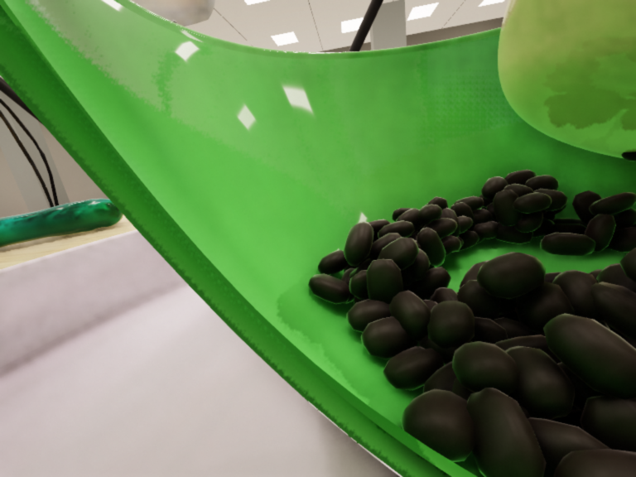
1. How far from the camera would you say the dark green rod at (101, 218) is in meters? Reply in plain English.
The scene depth at the dark green rod at (101, 218) is 0.239m.
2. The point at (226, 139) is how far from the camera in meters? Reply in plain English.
The point at (226, 139) has a depth from the camera of 0.069m.
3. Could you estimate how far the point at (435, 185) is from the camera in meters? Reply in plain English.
The scene depth at the point at (435, 185) is 0.109m.
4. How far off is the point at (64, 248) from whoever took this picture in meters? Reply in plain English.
Measured from the camera, the point at (64, 248) is 0.194m away.
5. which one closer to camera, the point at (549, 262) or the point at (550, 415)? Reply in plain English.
For the point at (549, 262) versus the point at (550, 415), closer to the camera is the point at (550, 415).
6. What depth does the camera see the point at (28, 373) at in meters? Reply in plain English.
The point at (28, 373) sits 0.065m from the camera.
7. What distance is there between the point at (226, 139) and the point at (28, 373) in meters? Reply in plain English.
The point at (28, 373) lies at a distance from the point at (226, 139) of about 0.067m.
